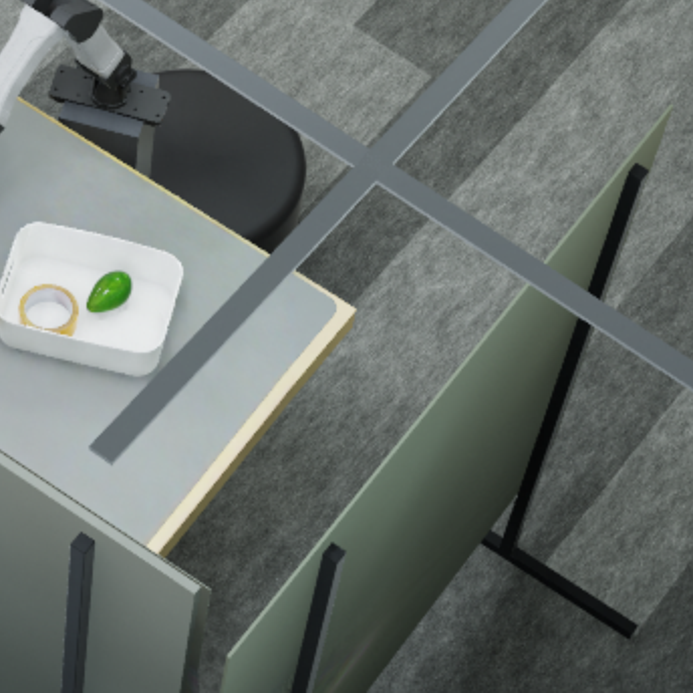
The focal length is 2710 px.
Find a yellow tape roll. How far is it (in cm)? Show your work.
Position in the image: (29, 301)
Endpoints: (20, 300), (78, 314)
Apparent size = √((78 - 20)² + (314 - 300)²) = 60 px
Physical size ≈ 9.6 cm
Distance from the camera = focal length · physical size / apparent size = 2710 · 9.6 / 60 = 433.6 cm
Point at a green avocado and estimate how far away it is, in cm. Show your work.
Position in the image: (105, 301)
Endpoints: (91, 311), (128, 274)
Apparent size = √((128 - 91)² + (311 - 274)²) = 52 px
Physical size ≈ 8.8 cm
Distance from the camera = focal length · physical size / apparent size = 2710 · 8.8 / 52 = 458.6 cm
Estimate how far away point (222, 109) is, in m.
5.39
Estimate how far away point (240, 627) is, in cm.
502.0
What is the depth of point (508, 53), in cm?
584.9
